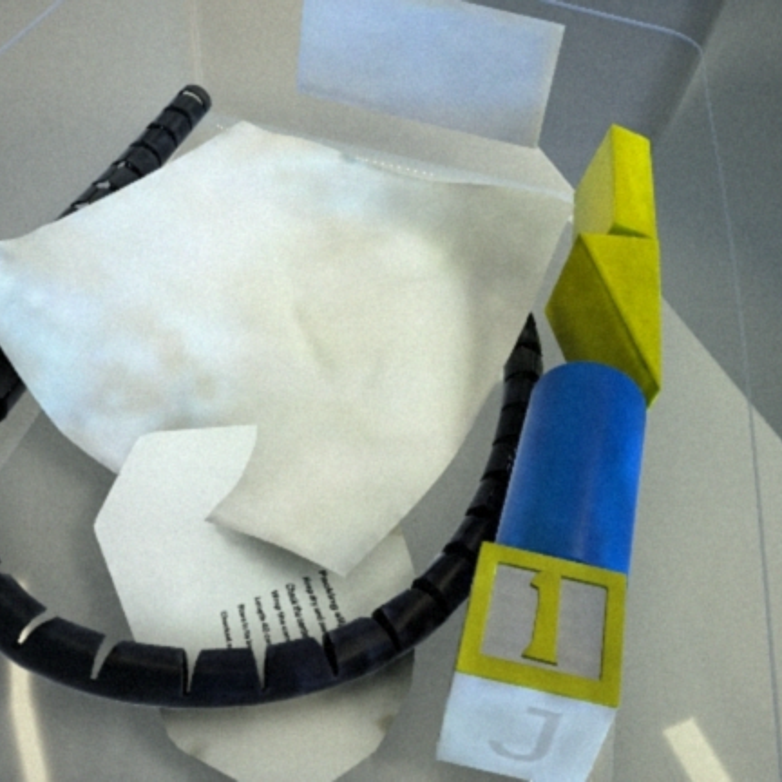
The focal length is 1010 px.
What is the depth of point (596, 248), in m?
0.28
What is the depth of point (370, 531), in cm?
21.3
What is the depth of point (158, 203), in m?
0.28
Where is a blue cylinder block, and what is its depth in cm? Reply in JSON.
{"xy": [574, 448], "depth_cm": 21.6}
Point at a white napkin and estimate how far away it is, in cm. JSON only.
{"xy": [397, 277], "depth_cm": 27.8}
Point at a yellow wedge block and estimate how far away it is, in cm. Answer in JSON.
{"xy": [591, 321], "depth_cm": 27.1}
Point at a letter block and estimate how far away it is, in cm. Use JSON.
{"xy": [558, 668], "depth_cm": 17.6}
